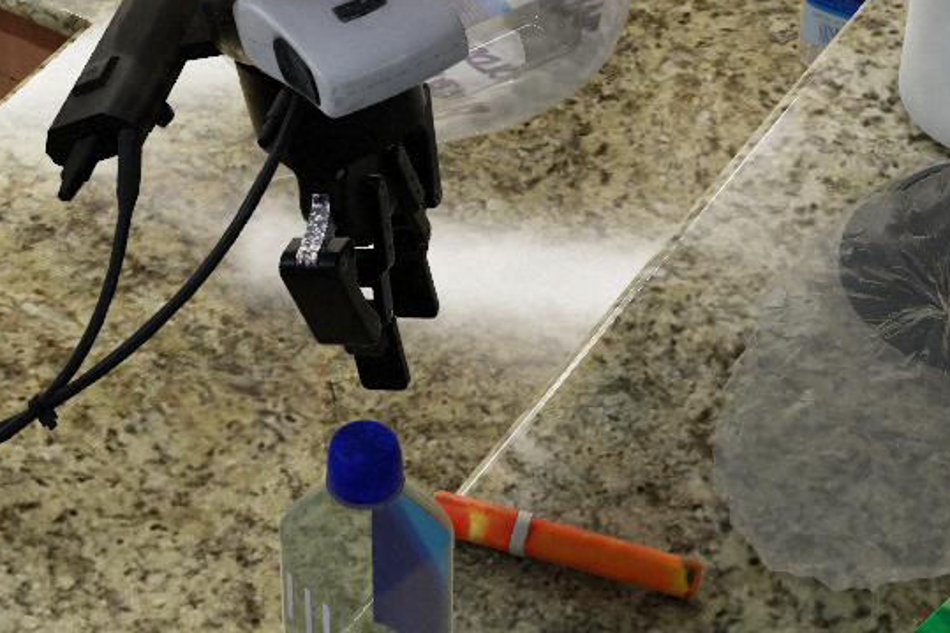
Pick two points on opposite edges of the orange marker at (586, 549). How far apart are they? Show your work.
Physical span ≈ 8.8 cm
Edge pixels: (513, 531), (699, 579)
Span in the image = √((699 - 513)² + (579 - 531)²) = 192 px
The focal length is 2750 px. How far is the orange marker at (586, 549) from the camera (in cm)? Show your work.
Distance = focal length × physical span / span in the image = 2750 × 8.8 / 192 = 126.0 cm
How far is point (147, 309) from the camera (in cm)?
158.3
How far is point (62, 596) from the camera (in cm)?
142.5
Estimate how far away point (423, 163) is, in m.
1.240
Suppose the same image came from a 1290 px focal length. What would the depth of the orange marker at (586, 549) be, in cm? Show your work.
Distance = focal length × physical span / span in the image = 1290 × 8.8 / 192 = 59.1 cm
